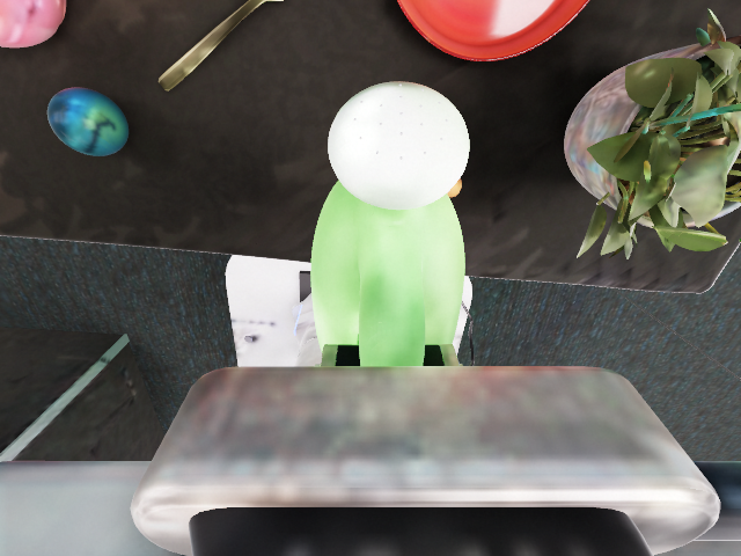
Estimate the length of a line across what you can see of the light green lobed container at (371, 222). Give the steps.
Actual size ~ 5.6 cm
Opposite edges: (318, 221), (459, 226)
Apparent size = sqrt((459 - 318)**2 + (226 - 221)**2) = 141 px
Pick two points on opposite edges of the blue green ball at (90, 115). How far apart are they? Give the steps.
Actual size ~ 6.1 cm
Opposite edges: (74, 149), (102, 93)
Apparent size = sqrt((102 - 74)**2 + (149 - 93)**2) = 63 px
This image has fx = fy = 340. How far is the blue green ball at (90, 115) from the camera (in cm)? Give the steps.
Distance = focal length * actual size / apparent size = 340 * 6.1 / 63 = 32.9 cm
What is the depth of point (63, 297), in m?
1.17
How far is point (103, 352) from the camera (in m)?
1.16
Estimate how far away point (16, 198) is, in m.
0.41
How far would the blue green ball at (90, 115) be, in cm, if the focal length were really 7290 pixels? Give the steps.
Distance = focal length * actual size / apparent size = 7290 * 6.1 / 63 = 705.9 cm
